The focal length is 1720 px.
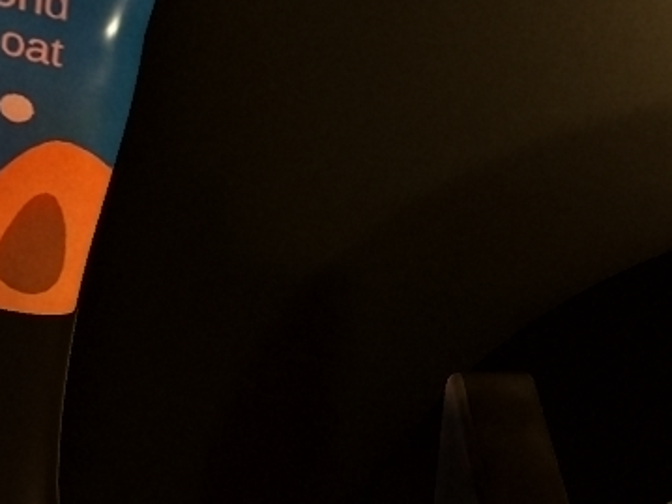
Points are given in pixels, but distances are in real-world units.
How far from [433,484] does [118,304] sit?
53 millimetres

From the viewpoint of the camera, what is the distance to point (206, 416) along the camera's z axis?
0.263 meters

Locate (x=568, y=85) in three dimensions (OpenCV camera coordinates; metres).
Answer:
(0.031, -0.022, 0.235)

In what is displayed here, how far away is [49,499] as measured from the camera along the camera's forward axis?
0.253 meters

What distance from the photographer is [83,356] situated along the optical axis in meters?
0.255

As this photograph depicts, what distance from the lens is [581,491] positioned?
0.742ft

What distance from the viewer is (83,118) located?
214 mm

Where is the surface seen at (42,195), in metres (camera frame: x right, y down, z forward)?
(-0.038, -0.007, 0.219)

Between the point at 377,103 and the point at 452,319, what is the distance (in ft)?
0.127

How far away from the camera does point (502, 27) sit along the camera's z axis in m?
0.229

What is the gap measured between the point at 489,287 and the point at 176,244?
46mm

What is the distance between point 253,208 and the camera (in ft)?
0.794

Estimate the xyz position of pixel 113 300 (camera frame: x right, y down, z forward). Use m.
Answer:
(-0.032, 0.007, 0.249)

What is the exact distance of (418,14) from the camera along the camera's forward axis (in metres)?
0.227

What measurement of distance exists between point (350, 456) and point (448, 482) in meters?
0.126

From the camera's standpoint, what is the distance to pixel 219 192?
9.45 inches
